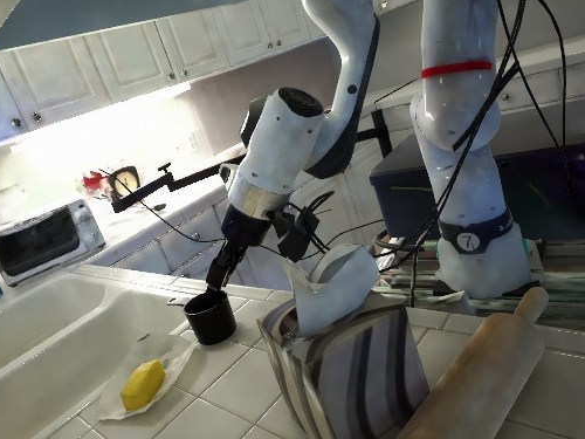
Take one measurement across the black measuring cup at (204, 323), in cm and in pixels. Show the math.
Actual size ≈ 9.1 cm
Edge pixels: (195, 296), (212, 345)
Size in pixels = √((212 - 195)² + (345 - 296)²) = 52 px
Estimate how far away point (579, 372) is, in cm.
42.7
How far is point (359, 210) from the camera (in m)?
2.583
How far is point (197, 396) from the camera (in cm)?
60.4
